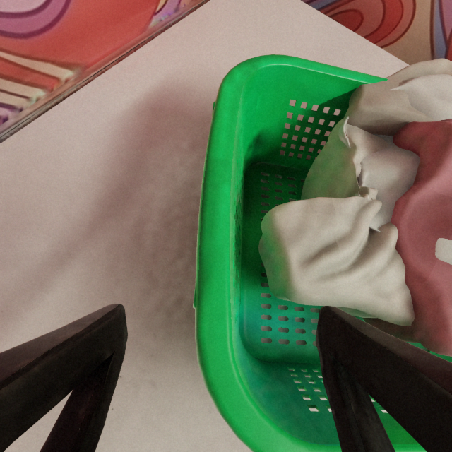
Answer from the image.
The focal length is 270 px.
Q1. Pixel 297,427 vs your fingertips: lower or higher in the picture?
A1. lower

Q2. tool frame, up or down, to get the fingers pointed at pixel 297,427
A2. down

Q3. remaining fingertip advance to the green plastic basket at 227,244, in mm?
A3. roughly 61 mm

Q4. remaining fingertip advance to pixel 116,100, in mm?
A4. roughly 251 mm

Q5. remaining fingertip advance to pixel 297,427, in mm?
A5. roughly 17 mm

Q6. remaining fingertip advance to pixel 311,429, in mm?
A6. roughly 18 mm

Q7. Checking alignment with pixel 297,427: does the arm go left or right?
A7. right

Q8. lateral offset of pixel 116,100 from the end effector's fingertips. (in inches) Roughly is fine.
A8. 5 in left

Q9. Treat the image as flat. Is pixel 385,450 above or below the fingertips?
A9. below

